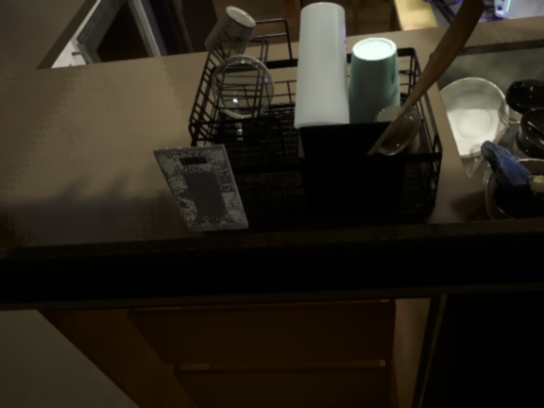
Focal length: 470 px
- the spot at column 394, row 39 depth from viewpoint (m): 1.00
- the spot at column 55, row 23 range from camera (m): 1.33
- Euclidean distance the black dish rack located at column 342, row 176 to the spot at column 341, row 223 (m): 0.09
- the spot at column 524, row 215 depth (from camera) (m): 0.60
